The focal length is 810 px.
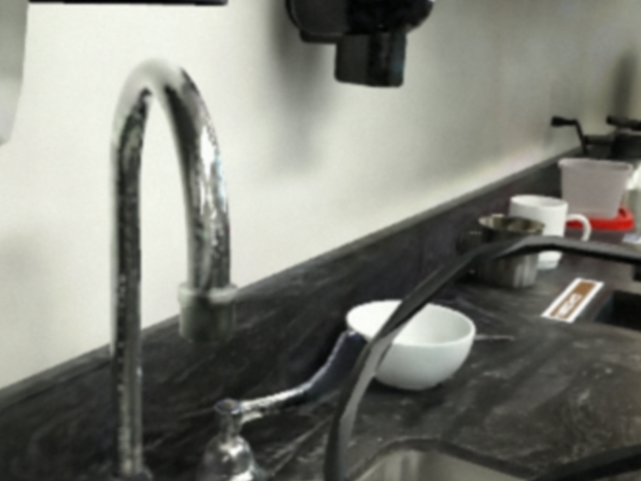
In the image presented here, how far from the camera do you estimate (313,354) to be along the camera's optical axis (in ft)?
2.498

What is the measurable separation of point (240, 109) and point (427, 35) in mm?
368

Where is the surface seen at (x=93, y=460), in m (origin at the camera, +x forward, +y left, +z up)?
(0.521, 0.146, -0.142)

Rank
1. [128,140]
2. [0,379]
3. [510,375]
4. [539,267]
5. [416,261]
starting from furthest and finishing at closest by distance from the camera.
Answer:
[539,267], [416,261], [510,375], [0,379], [128,140]

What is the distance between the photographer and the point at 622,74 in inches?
76.51

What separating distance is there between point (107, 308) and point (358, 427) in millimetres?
242

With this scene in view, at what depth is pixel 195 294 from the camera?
301 millimetres

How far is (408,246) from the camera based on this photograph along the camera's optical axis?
36.14 inches

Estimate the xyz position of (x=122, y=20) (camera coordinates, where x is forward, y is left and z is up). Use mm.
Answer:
(502, 126, 140)

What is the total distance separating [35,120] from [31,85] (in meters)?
0.020

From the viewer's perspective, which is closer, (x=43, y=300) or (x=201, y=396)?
(x=43, y=300)

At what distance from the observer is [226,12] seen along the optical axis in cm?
59.3

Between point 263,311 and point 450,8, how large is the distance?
0.491 metres

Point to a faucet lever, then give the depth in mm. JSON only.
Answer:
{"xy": [348, 346], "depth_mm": 573}

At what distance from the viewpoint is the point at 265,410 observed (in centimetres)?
55.5

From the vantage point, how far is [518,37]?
1208mm

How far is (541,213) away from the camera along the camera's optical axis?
3.642 ft

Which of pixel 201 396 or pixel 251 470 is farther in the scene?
pixel 201 396
